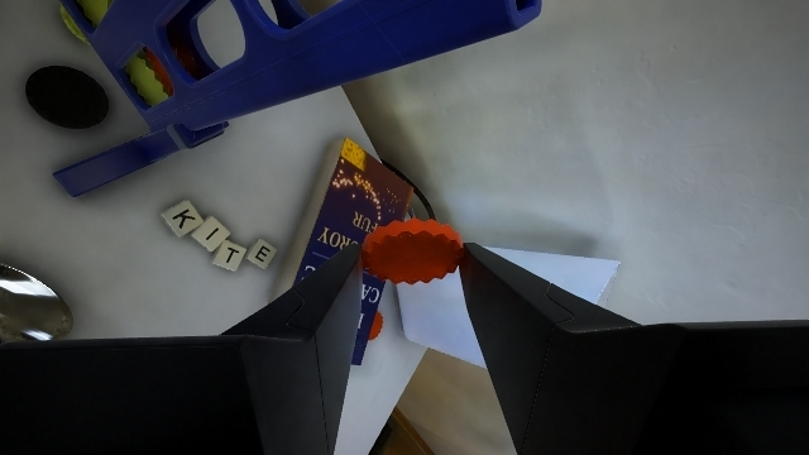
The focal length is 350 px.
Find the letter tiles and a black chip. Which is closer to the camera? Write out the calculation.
Letter tiles: at (177, 218), depth ≈ 23.2 cm
Black chip: at (57, 90), depth ≈ 18.6 cm
Comparison: 18.6 < 23.2
Closer: black chip
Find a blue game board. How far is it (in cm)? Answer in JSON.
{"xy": [330, 36], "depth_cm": 7.9}
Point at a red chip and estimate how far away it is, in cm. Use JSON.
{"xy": [431, 245], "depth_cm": 10.3}
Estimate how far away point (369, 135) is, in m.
0.434
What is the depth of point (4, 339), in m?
0.172
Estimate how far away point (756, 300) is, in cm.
30.2
